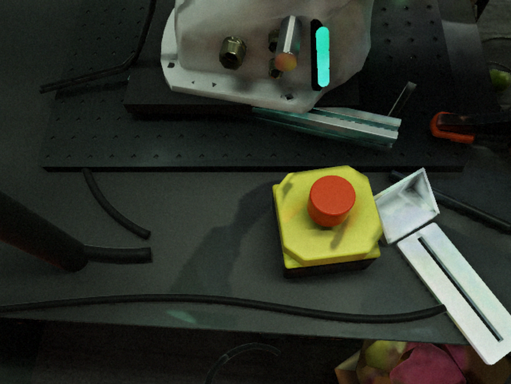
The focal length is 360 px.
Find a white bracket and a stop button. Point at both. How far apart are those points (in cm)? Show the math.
White bracket: pixel (484, 348), depth ≈ 29.4 cm
Stop button: pixel (309, 221), depth ≈ 28.9 cm
Difference across the image ≈ 17.8 cm
Depth difference = 29.4 − 28.9 = 0.5 cm
Straight-line distance = √(difference across the image² + depth difference²) = √(17.8² + 0.5²) = 17.8 cm
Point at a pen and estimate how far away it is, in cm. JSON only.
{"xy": [477, 211], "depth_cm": 33.2}
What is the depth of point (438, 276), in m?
0.32
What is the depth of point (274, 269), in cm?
34.3
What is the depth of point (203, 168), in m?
0.38
